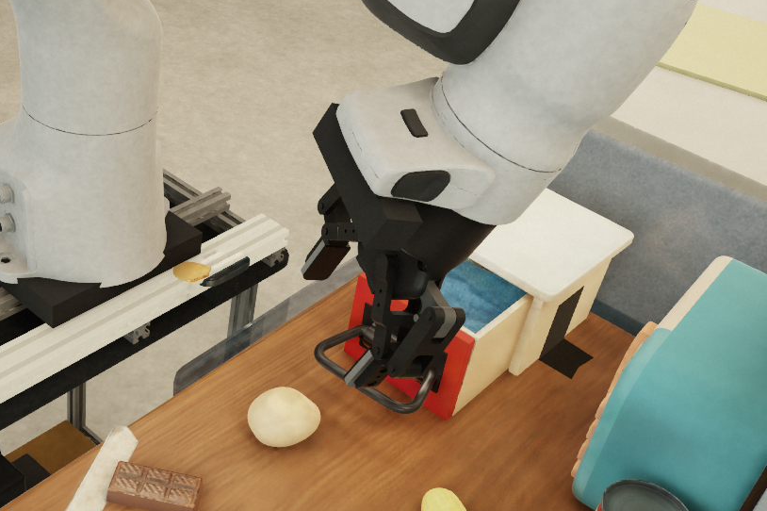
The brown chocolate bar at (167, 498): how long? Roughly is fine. about 7 cm
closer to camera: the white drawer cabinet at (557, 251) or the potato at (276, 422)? the potato
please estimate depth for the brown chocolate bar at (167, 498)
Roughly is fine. about 71 cm
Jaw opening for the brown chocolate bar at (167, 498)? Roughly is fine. about 3 cm
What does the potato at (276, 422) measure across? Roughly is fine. about 5 cm
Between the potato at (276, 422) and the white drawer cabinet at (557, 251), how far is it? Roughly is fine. about 30 cm
